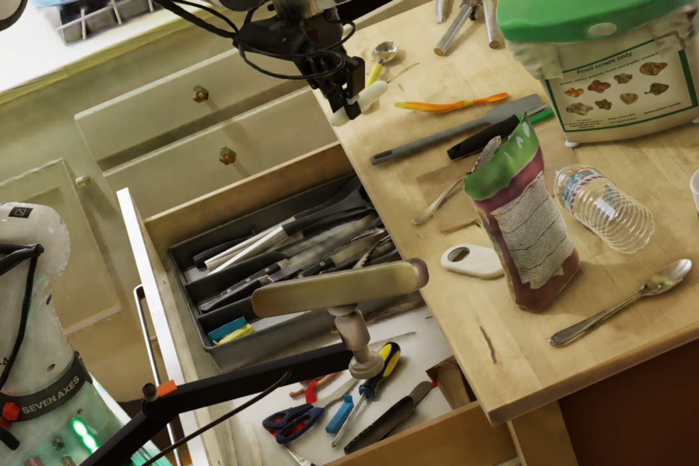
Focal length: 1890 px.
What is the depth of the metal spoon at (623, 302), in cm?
228.7
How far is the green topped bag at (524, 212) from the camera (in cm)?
235.0
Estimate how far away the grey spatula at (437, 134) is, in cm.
267.9
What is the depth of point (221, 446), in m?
2.566
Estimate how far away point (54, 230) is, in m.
2.312
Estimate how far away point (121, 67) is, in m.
3.378
